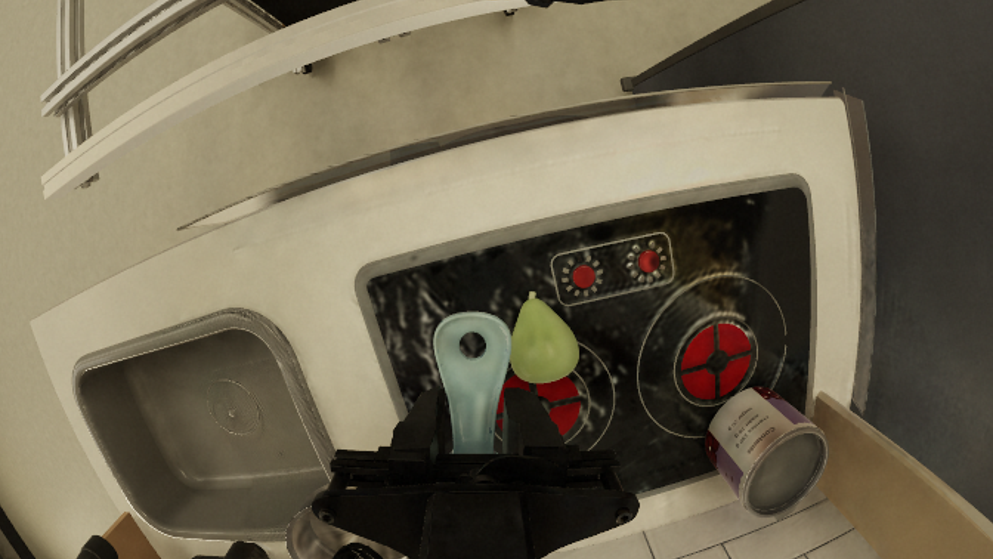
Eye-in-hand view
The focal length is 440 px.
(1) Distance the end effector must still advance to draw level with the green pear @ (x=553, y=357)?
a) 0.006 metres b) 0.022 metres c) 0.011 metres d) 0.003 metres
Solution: b) 0.022 metres
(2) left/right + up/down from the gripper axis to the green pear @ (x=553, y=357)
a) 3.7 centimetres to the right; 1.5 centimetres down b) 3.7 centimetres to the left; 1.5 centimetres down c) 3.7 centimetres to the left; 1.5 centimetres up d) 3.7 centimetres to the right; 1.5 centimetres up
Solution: d) 3.7 centimetres to the right; 1.5 centimetres up
